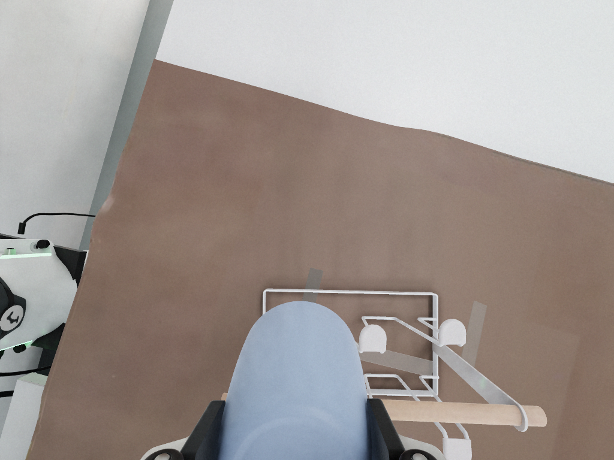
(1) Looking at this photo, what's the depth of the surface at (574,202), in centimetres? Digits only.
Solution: 43.3
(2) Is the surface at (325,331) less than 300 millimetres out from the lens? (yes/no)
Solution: Yes
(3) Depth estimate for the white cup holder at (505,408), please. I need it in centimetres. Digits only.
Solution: 24.2
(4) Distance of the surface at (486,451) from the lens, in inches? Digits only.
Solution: 16.2
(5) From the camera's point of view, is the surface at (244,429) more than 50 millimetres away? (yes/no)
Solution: Yes
